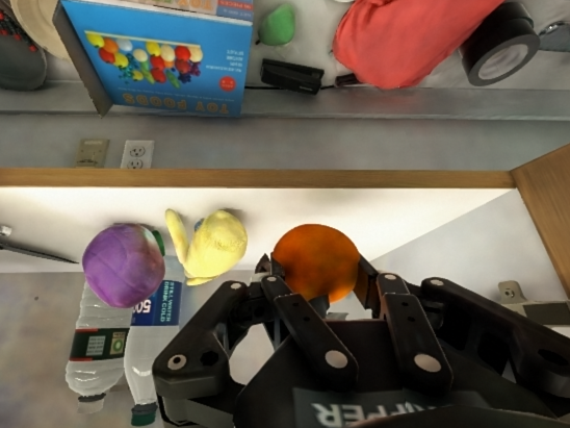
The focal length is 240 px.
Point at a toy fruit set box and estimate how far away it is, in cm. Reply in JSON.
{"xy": [134, 40], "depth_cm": 40.2}
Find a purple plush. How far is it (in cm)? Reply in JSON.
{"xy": [128, 282], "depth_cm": 22.8}
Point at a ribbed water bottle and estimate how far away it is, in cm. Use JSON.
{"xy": [106, 322], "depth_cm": 31.3}
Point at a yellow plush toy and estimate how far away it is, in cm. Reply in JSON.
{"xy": [222, 237], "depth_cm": 20.7}
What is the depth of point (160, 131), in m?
0.626
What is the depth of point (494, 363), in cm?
9.3
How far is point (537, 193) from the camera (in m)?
0.187
